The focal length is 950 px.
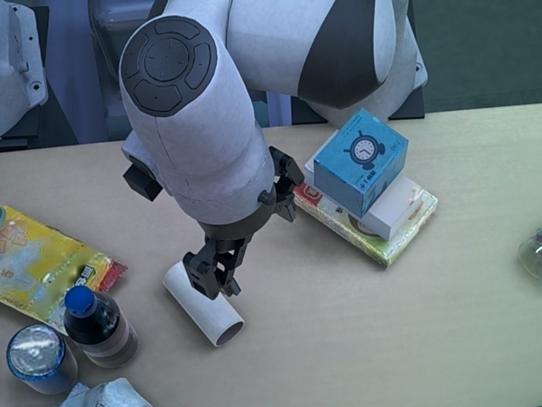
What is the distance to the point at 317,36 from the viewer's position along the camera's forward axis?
2.195 ft

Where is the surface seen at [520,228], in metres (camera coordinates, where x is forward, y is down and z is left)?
(1.144, 0.030, -0.302)

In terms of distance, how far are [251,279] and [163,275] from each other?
107 millimetres

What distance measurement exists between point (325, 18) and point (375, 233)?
481mm

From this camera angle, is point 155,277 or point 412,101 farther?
point 412,101

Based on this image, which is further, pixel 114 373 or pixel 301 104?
pixel 301 104

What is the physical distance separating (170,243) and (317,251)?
18.0 cm

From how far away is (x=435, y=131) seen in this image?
3.952 feet

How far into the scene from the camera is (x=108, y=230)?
1.17 meters

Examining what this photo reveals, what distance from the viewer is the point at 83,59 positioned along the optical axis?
170.1cm

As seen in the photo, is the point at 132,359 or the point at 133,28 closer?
the point at 132,359

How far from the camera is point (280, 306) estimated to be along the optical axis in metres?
1.12

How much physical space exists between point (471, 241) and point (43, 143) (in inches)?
23.44

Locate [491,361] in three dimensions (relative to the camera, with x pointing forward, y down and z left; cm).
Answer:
(107.9, 18.0, -25.1)

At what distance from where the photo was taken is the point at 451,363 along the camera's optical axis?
108.0cm

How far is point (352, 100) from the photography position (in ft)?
2.31

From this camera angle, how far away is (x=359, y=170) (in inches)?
40.39

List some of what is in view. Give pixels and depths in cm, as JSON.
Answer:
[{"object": "blue box", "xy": [366, 172], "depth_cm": 102.5}, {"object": "dark bottle", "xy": [113, 334], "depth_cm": 100.6}, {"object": "food box", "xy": [337, 215], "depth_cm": 112.3}, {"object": "dark blue can", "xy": [37, 356], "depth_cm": 101.8}]
